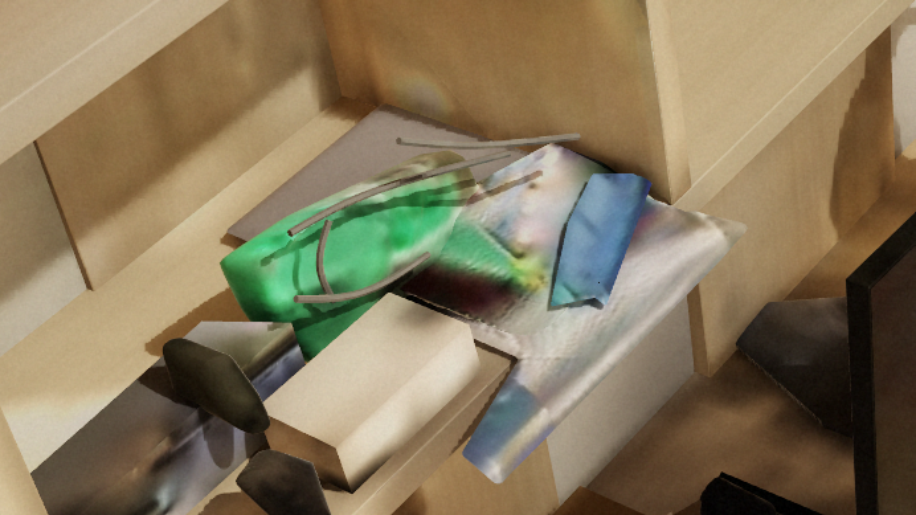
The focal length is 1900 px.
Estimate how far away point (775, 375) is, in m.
1.537
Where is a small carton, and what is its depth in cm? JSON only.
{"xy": [354, 399], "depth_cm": 85.3}
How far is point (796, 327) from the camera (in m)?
1.565
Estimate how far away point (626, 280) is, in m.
0.928
